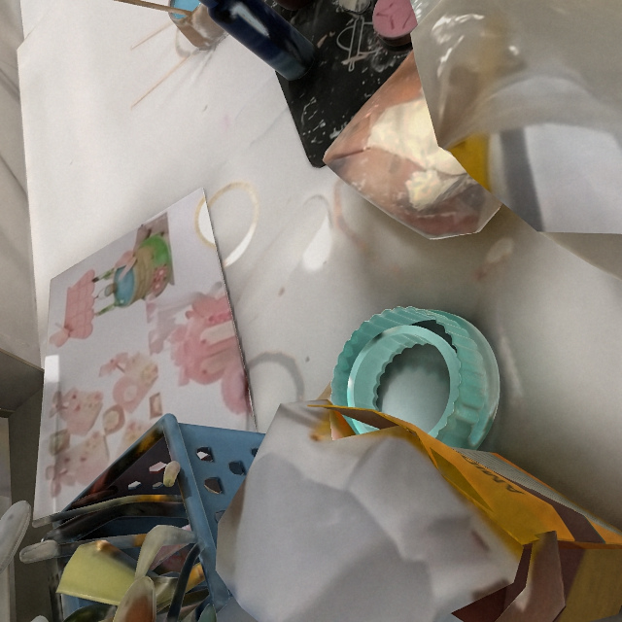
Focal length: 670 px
(1) I'd like the distance from the camera to the blue bottle @ [295, 51]. Answer in cm.
Solution: Maybe 47.9 centimetres.
(2) Pixel [338, 590] — depth (cm)?
Solution: Roughly 17.9 centimetres from the viewpoint.
(3) Which has more distance from the camera: pixel [80, 570] or pixel [65, 540]?
Solution: Pixel [65, 540], it's more distant.
(4) closer to camera: pixel [218, 321] or pixel [569, 3]?
Solution: Pixel [569, 3] is in front.
(5) Give me the range from the camera to pixel [541, 562]. Answer in cm.
Solution: The depth is 17.3 centimetres.
(6) What distance separates pixel [520, 78] from the camera (cm)?
Solution: It's 17.3 centimetres away.
